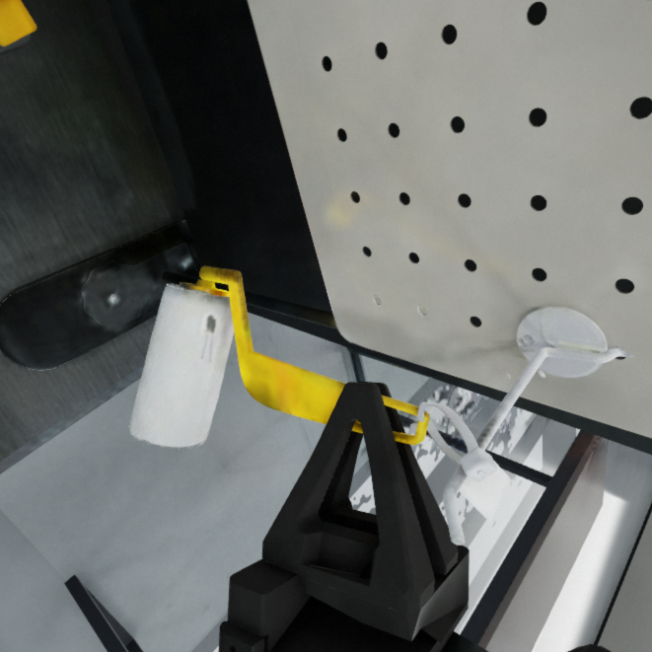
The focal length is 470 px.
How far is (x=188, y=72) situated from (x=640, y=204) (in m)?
0.32

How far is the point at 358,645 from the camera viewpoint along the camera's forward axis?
0.17 metres

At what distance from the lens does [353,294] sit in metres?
0.27

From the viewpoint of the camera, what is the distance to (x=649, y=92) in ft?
0.43

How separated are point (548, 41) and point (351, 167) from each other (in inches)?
3.78

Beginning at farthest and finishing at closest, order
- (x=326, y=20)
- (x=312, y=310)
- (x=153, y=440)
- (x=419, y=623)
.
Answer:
(x=312, y=310) → (x=153, y=440) → (x=326, y=20) → (x=419, y=623)

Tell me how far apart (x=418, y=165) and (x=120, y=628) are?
1624mm

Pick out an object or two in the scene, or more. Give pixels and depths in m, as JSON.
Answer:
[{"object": "yellow handled paint roller", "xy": [193, 374], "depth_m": 0.241}]

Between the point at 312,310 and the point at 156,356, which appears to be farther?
the point at 312,310

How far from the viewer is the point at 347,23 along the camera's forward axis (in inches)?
7.15

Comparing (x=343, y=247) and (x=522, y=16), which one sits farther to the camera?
(x=343, y=247)

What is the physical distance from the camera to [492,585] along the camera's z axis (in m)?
0.99

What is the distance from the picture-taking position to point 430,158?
18.8 cm

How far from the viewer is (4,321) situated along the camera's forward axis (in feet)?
1.28

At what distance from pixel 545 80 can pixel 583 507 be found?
1.40 metres

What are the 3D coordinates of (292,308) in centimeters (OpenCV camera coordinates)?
(-2.5, -1.3, 34.7)

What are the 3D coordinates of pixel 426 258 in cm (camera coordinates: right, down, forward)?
(4.6, -3.1, 21.7)

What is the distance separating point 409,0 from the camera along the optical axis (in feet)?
0.53
